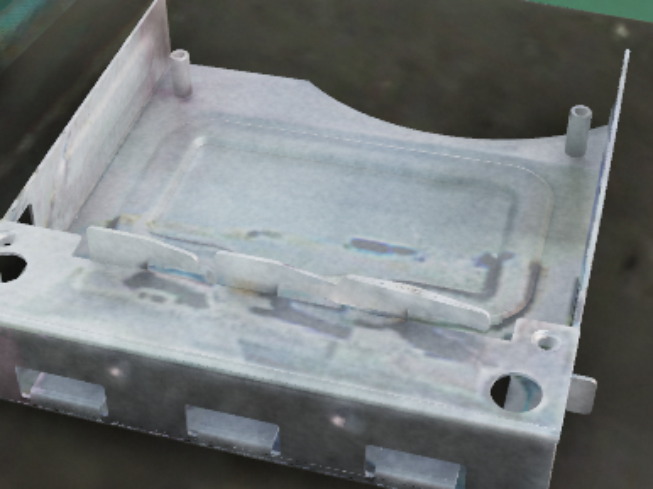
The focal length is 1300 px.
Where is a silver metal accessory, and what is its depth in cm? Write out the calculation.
Pixel: (332, 242)
Edges: (40, 163), (586, 287)
Span in the image = √((586 − 40)² + (287 − 163)²) = 560 px
True span ≈ 11.3 cm
Distance = focal length × true span ÷ span in the image = 1300 × 11.3 ÷ 560 = 26.2 cm
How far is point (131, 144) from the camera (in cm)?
30.1
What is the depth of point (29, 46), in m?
0.341
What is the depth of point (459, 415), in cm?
20.5
